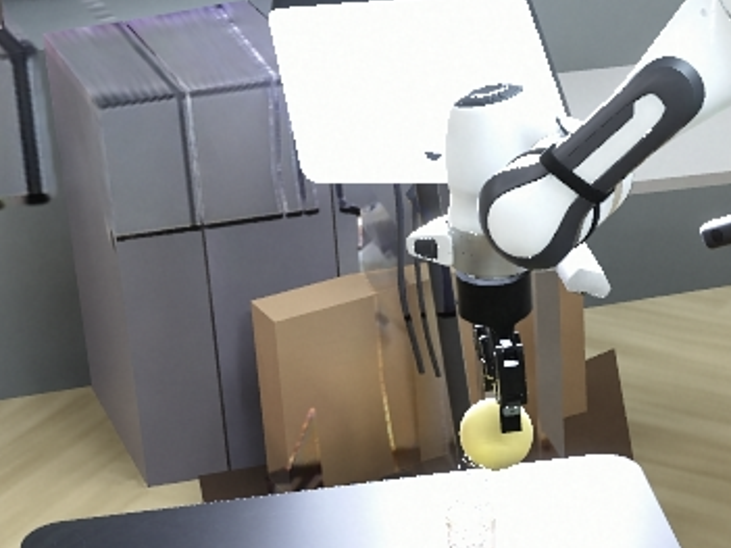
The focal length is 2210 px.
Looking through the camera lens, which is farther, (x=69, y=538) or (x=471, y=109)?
(x=69, y=538)

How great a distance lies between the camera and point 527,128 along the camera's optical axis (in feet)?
6.85

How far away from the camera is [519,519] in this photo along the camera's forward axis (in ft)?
7.84

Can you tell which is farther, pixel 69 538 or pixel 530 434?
pixel 69 538

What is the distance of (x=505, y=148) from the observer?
2093 mm

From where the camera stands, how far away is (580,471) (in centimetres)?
247.5

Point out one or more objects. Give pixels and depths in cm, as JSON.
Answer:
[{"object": "clear cylindrical container", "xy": [480, 521], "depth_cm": 226.5}]

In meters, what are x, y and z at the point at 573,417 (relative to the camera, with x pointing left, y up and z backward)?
(-0.386, -0.266, -4.105)

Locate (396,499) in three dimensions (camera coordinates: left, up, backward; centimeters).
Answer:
(-3.5, -25.0, -244.8)

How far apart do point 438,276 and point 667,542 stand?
854mm

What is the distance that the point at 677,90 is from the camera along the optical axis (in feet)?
6.28

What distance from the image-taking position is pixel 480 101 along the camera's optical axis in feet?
6.85

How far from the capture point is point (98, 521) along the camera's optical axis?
8.025 feet

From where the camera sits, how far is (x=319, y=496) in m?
2.46

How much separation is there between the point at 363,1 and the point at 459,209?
60.9 cm

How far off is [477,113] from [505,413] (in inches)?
12.07

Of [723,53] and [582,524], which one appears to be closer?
[723,53]

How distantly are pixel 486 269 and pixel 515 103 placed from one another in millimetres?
167
